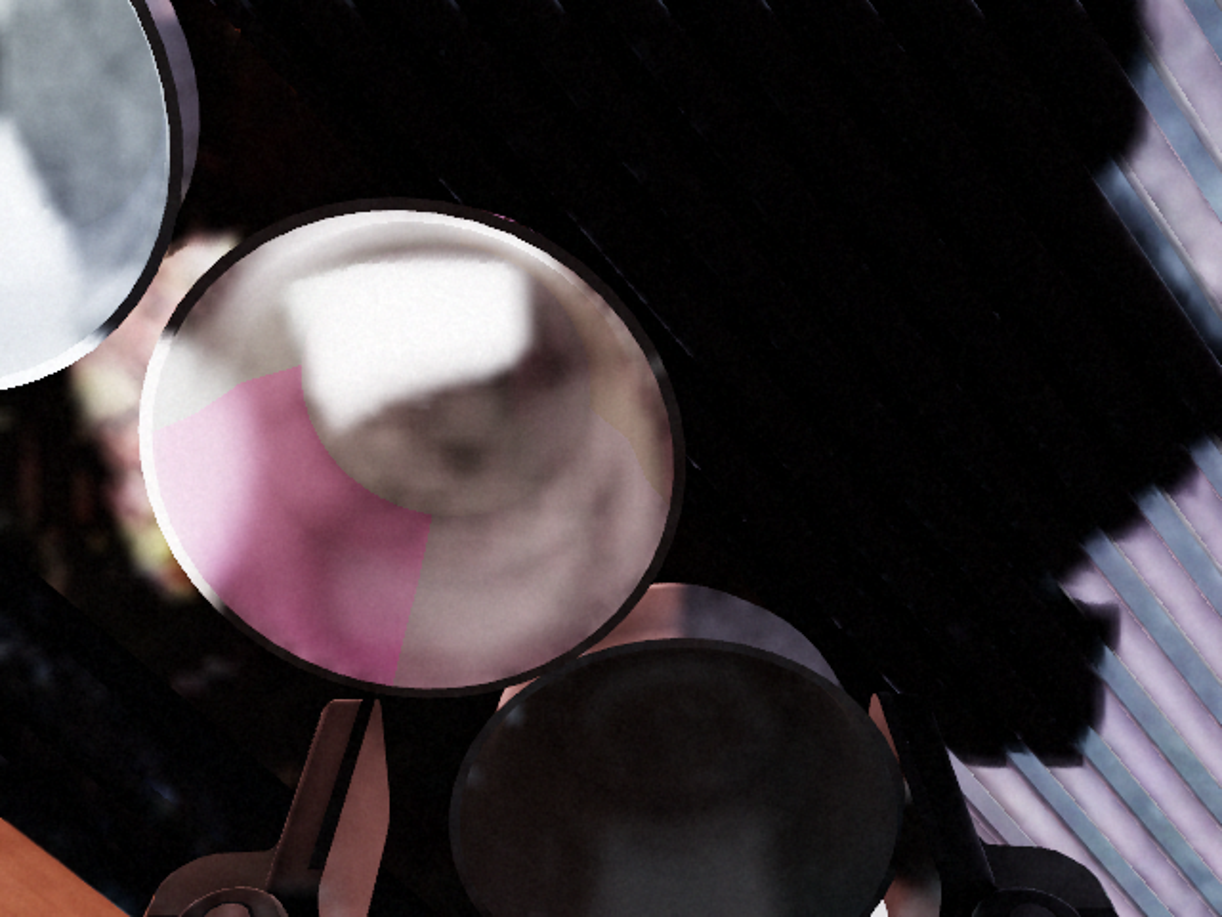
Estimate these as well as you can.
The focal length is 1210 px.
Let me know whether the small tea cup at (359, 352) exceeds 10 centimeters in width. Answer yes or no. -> No
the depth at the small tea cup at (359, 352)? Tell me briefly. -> Maybe 15.3 centimeters.
